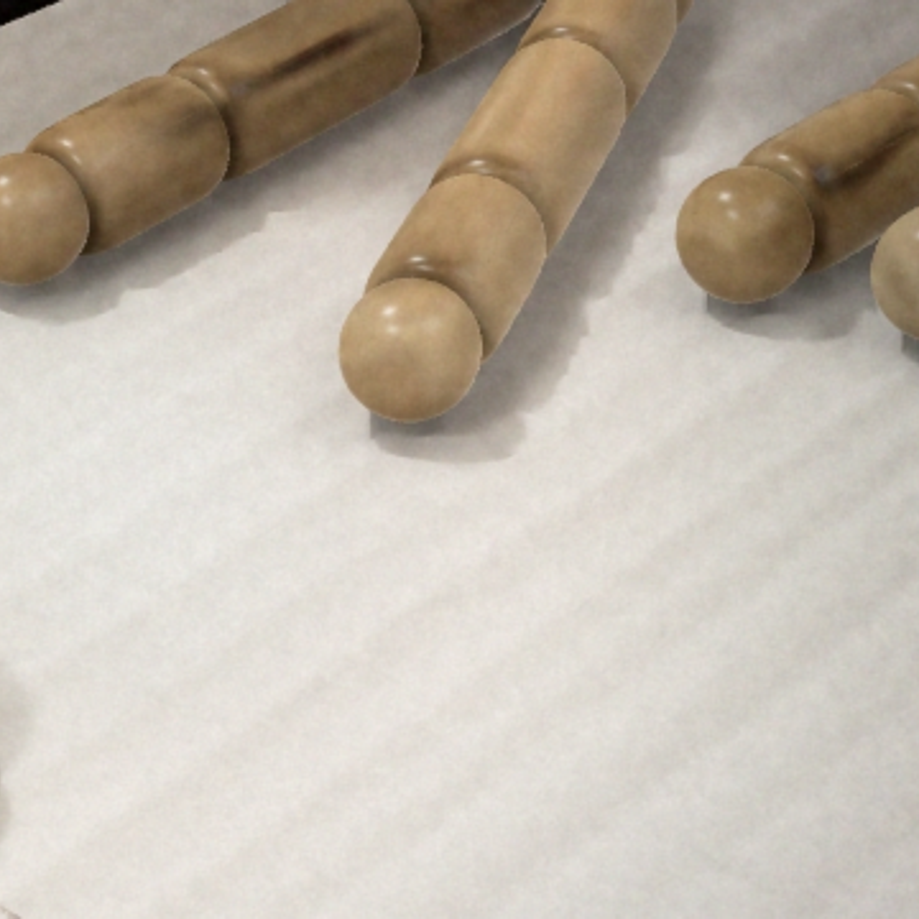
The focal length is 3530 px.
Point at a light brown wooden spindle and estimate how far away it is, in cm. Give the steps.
Location: (496, 172)
Endpoints: (444, 156), (566, 225)
Size in pixels = √((566 − 444)² + (225 − 156)²) = 140 px
Physical size ≈ 4.7 cm
Depth = focal length × physical size / size in pixels = 3530 × 4.7 / 140 = 118.5 cm
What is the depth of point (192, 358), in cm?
116.8
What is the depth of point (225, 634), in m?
1.03
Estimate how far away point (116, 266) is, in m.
1.23
